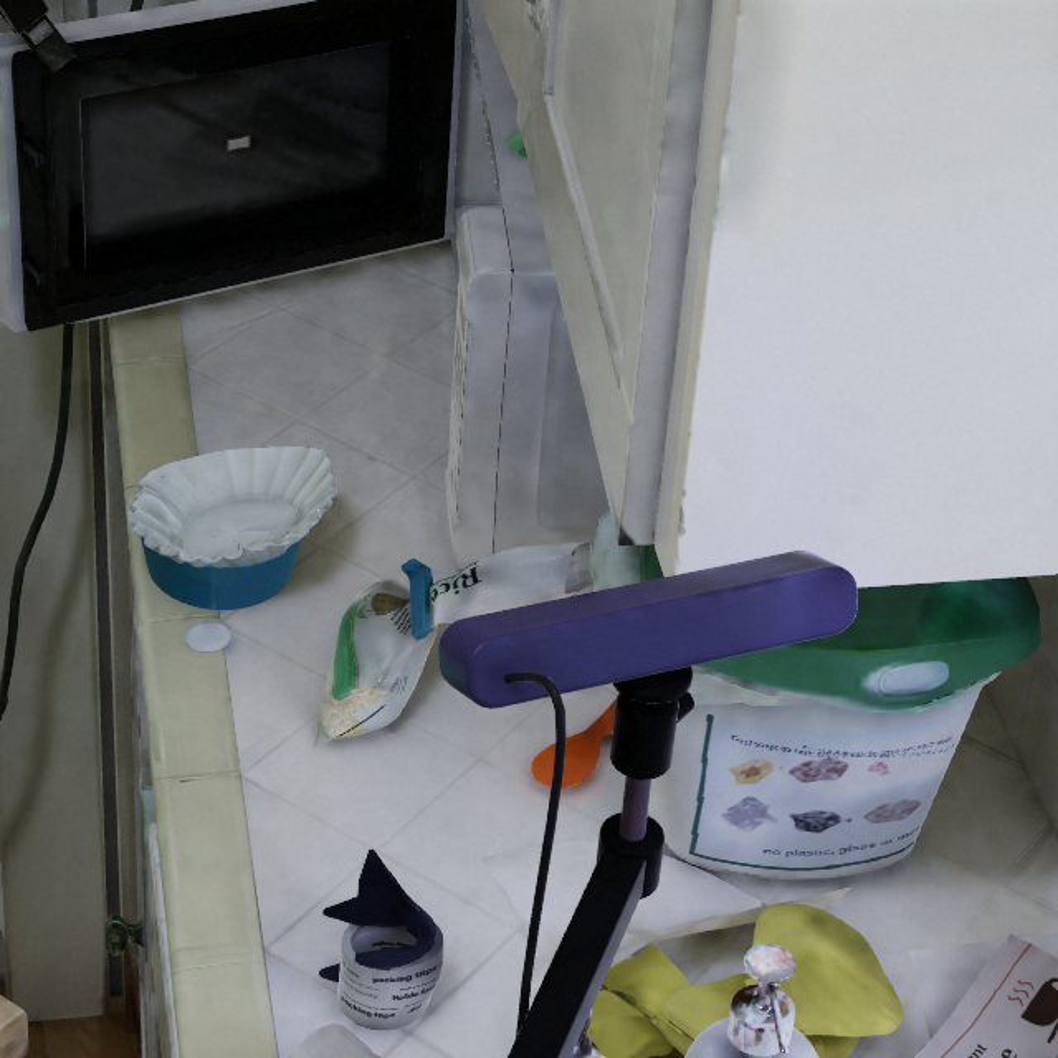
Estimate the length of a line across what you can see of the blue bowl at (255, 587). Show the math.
Physical size: about 9.4 cm
Edge pixels: (150, 574), (290, 574)
Size in the image = 290 - 150 = 140 px
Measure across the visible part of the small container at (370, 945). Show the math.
Physical size: about 8.0 cm
Edge pixels: (335, 904), (425, 1009)
Size in the image = sqrt((425 - 335)^2 + (1009 - 904)^2) = 138 px
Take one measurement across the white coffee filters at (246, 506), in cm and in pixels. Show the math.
Physical size: about 13.6 cm
Edge pixels: (130, 515), (331, 500)
Size in the image = sqrt((331 - 130)^2 + (515 - 500)^2) = 202 px
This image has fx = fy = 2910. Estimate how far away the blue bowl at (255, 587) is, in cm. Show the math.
Depth = focal length * physical size / size in the image = 2910 * 9.4 / 140 = 195.4 cm
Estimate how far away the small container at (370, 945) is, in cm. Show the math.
Depth = focal length * physical size / size in the image = 2910 * 8.0 / 138 = 168.7 cm
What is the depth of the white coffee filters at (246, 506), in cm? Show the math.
Depth = focal length * physical size / size in the image = 2910 * 13.6 / 202 = 195.9 cm
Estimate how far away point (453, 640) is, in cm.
114.4
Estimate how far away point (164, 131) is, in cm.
217.2
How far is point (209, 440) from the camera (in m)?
2.130
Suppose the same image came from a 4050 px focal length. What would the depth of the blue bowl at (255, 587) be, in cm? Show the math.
Depth = focal length * physical size / size in the image = 4050 * 9.4 / 140 = 271.9 cm
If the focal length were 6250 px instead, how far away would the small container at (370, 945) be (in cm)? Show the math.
Depth = focal length * physical size / size in the image = 6250 * 8.0 / 138 = 362.3 cm
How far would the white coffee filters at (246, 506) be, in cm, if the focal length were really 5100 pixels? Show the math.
Depth = focal length * physical size / size in the image = 5100 * 13.6 / 202 = 343.4 cm
